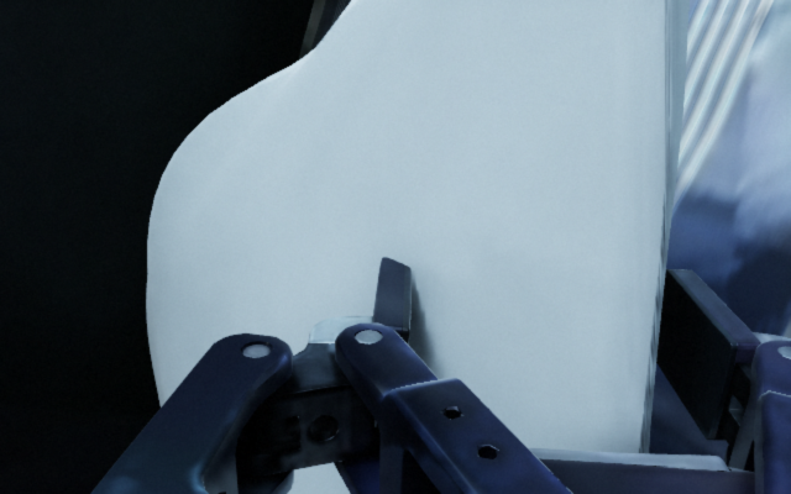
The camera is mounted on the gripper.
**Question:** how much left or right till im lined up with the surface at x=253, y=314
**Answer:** About 0.071 metres left.

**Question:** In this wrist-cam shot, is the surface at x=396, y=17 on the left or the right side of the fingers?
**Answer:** Left.

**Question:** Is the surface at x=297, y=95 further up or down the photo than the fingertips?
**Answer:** In the photo, the surface at x=297, y=95 appears further up.

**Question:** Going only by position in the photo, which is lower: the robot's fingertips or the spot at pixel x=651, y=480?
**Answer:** The spot at pixel x=651, y=480 is lower in the photo.

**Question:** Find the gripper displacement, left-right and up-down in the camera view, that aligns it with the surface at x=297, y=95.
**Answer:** 0.061 metres left and 0.039 metres up in the gripper's own frame.

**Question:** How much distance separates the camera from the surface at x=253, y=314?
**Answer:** 0.191 metres from the camera.

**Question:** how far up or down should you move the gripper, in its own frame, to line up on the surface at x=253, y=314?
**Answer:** For the arm to point straight at the surface at x=253, y=314, its up/down shift in the gripper's frame is 0.014 metres down.

